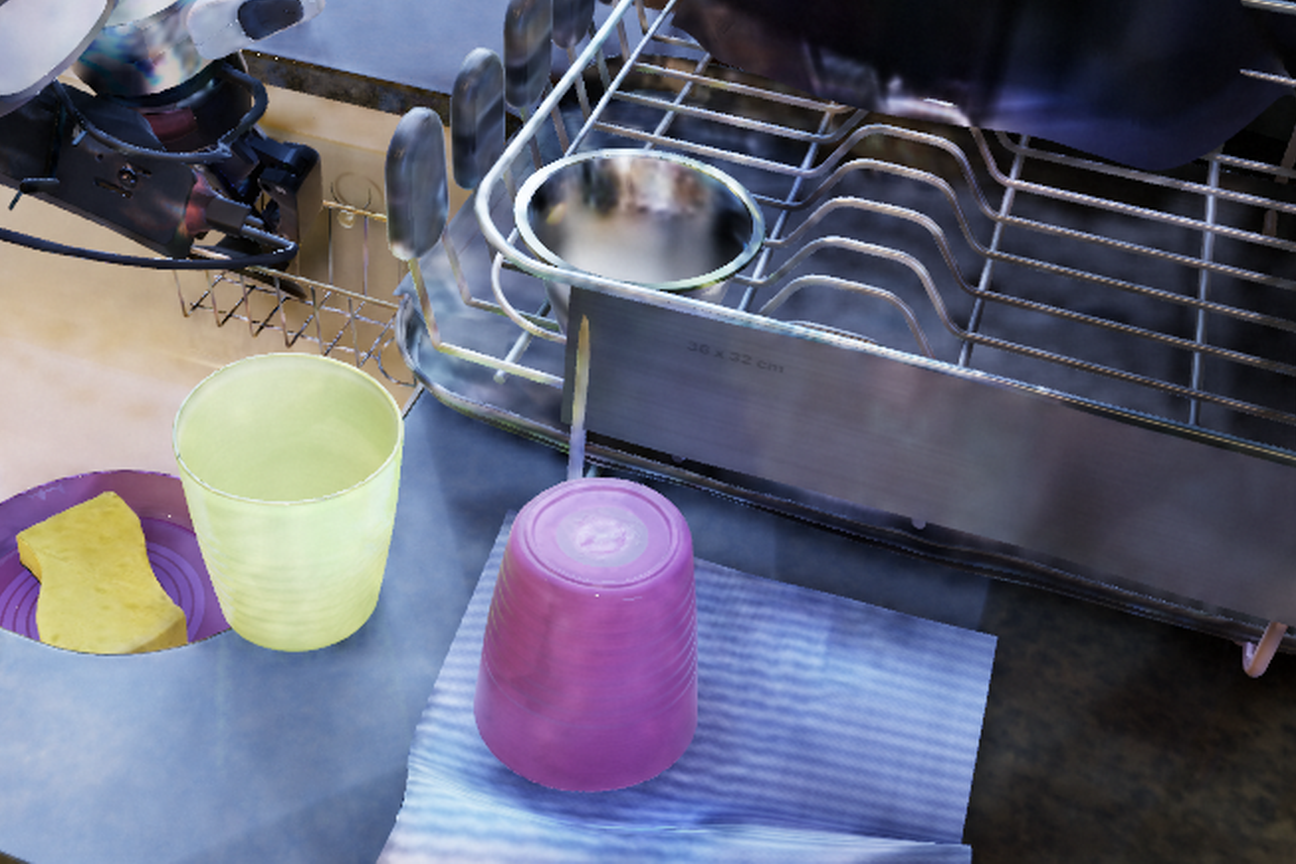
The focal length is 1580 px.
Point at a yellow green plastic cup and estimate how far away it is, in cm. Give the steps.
Location: (260, 512)
Edge pixels: (288, 352), (288, 651)
Size in the image = 651 - 352 = 299 px
Actual size ≈ 10.5 cm
Distance = focal length × actual size / size in the image = 1580 × 10.5 / 299 = 55.5 cm
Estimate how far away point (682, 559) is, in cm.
48.3
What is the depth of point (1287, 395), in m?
0.658
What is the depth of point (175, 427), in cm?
53.0
